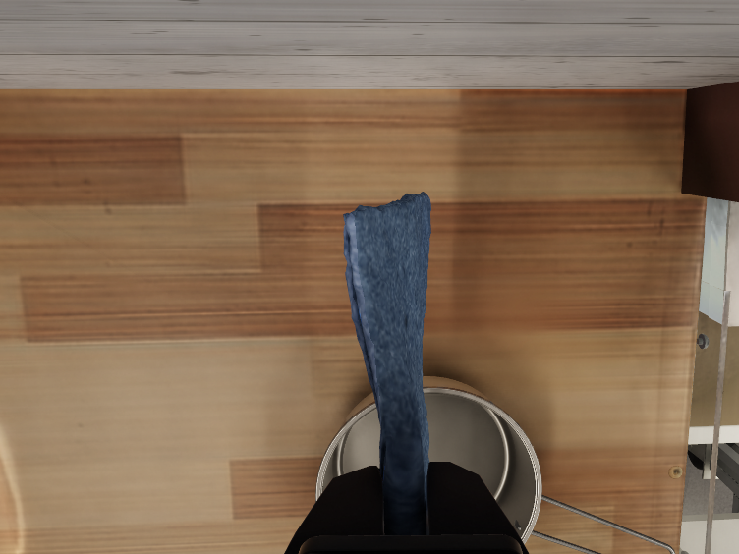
The distance between the lens and the silver metal pan near (472, 421) is 322 mm.
Comparing how far pixel (460, 390) and the blue cloth near (399, 237) are from the camera, the farther is pixel (460, 390).
From the viewpoint of this photo, pixel (531, 448) is 290 mm away.
